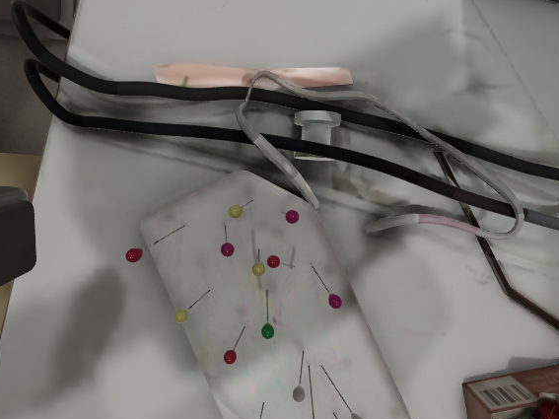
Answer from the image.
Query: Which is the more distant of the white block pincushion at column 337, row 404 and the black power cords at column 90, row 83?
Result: the white block pincushion
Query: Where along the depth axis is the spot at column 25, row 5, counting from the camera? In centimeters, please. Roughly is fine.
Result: 16 centimeters
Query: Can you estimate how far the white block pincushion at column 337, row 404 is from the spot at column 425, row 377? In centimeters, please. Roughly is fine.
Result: 6 centimeters
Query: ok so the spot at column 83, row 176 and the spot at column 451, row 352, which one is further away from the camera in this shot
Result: the spot at column 451, row 352
